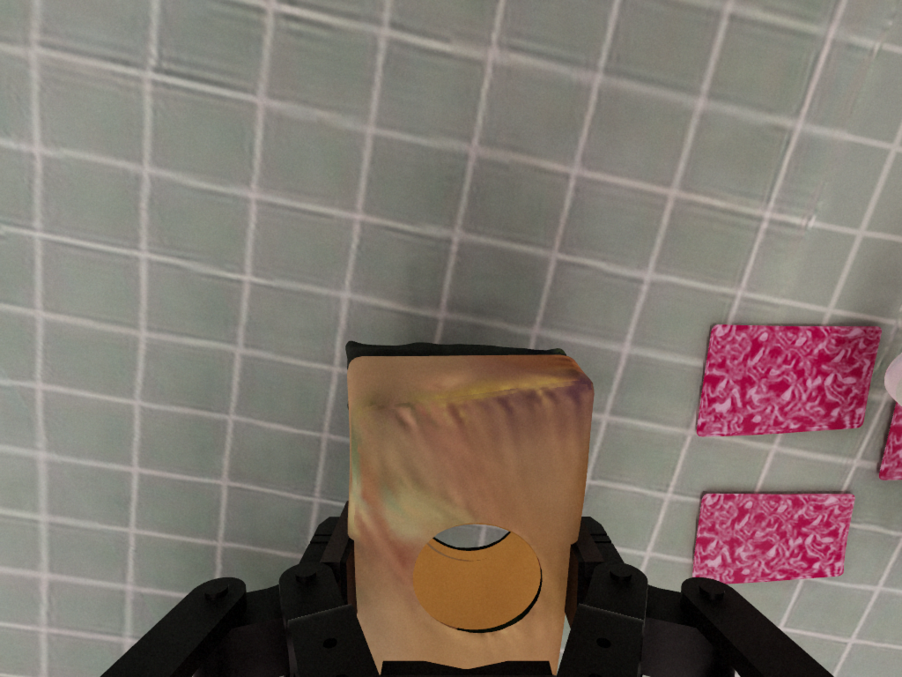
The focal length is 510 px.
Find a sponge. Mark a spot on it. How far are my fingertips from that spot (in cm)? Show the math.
Where the fingertips would meet: pixel (459, 532), depth: about 16.2 cm
Sponge: pixel (424, 407), depth: about 12.5 cm
Forward = object depth - fingertip depth = 12.5 - 16.2 = -3.7 cm
Right of the fingertips: about -0.9 cm
Down from the fingertips: about -4.4 cm
Distance = sqrt(forward^2 + right^2 + down^2) = sqrt((-3.7)^2 + (-0.9)^2 + (-4.4)^2) = 5.8 cm
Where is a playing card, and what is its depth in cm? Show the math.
Location: (751, 387)
Opposite edges: (703, 380), (870, 382)
Apparent span = sqrt((870 - 703)^2 + (382 - 380)^2) = 167 px
Physical span: about 8.6 cm
Depth = focal length * physical span / apparent span = 510 * 8.6 / 167 = 26.3 cm
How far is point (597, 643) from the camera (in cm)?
9.2
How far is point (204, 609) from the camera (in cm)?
10.7
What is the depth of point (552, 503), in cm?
13.0
